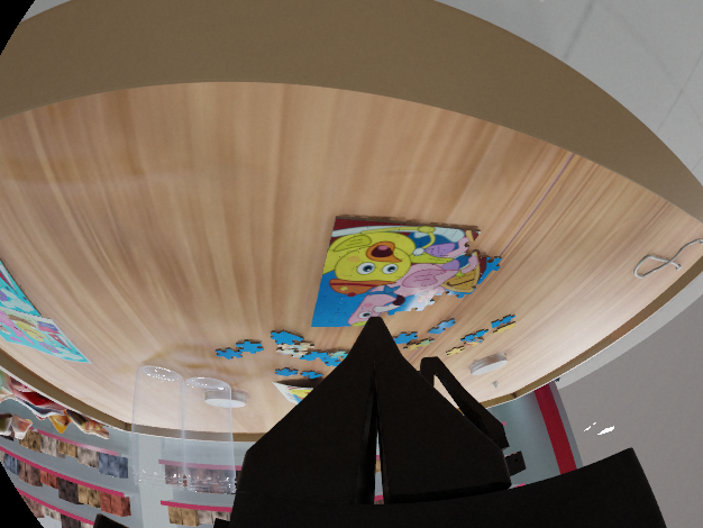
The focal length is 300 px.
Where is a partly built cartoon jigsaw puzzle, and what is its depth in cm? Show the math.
Pixel: (436, 279)
Opposite edges: (348, 281), (469, 268)
Size in pixels = √((469 - 348)² + (281 - 268)²) = 122 px
Physical size ≈ 7.3 cm
Distance = focal length · physical size / size in pixels = 300 · 7.3 / 122 = 18.0 cm
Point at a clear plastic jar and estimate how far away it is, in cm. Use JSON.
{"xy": [158, 387], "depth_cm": 20.6}
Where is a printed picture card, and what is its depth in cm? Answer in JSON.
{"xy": [61, 345], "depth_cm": 16.1}
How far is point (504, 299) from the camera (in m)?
0.23
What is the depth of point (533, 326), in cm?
31.6
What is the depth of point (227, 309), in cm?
16.6
